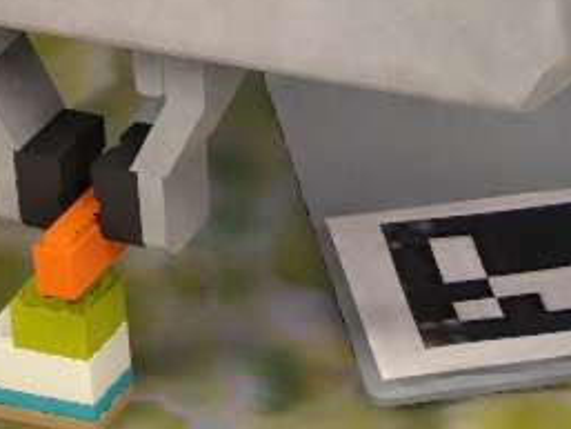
Prompt: Can you measure the white toy block at (x=72, y=374) to the orange toy block at (x=67, y=245) (cm)?
Response: 3.4

Prompt: I want to know how far the orange toy block at (x=67, y=245) is from the camera. [cm]
Response: 85.7

Prompt: Which of point (x=467, y=170) and point (x=434, y=18) is the camera farther from?
Response: point (x=467, y=170)

Prompt: In this image, is the white toy block at (x=72, y=374) over 170 cm away from the camera?
Response: No

Prompt: From the camera, how far is point (x=387, y=381) (cm)?
Response: 89.1

Prompt: If I'm looking through this camera, how far away is point (x=347, y=418) (cm)?
Response: 88.6

Prompt: Tell me how far into the scene point (x=314, y=234) sits, measured from the camera. [cm]
Response: 94.7

